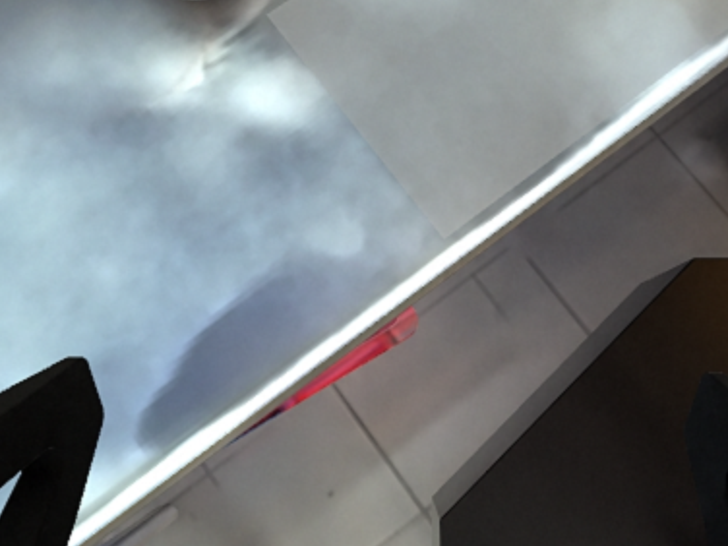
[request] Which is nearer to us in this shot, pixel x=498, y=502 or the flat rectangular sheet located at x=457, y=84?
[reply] The flat rectangular sheet located at x=457, y=84.
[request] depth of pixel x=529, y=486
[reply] 856 mm.
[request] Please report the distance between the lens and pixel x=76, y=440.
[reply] 109 mm.
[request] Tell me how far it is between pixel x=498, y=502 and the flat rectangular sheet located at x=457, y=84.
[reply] 669 mm.
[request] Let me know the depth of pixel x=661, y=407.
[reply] 866 mm.
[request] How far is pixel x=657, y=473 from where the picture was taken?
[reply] 851 mm.
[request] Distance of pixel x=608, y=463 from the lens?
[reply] 856 mm.
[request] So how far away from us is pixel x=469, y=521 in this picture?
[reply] 852 mm.
